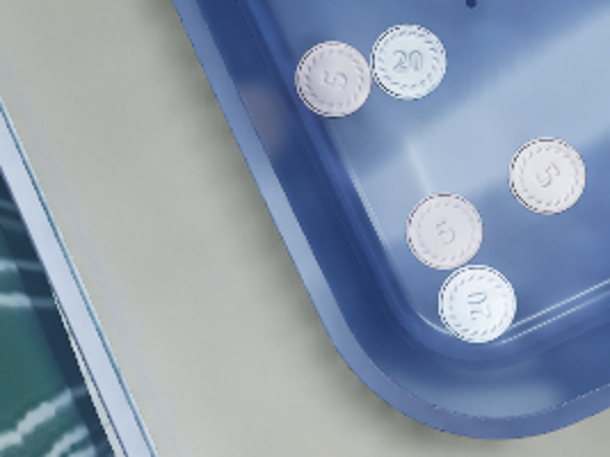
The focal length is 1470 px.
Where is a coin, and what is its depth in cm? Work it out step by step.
Location: (336, 69)
Endpoints: (306, 52), (360, 107)
Apparent size = √((360 - 306)² + (107 - 52)²) = 77 px
Physical size ≈ 2.4 cm
Distance = focal length · physical size / apparent size = 1470 · 2.4 / 77 = 45.8 cm
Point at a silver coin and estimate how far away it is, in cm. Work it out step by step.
Location: (483, 293)
Endpoints: (439, 303), (516, 303)
Apparent size = 516 - 439 = 77 px
Physical size ≈ 2.4 cm
Distance = focal length · physical size / apparent size = 1470 · 2.4 / 77 = 45.8 cm
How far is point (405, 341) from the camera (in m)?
0.446
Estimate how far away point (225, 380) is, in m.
0.460
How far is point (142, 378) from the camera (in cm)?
46.1
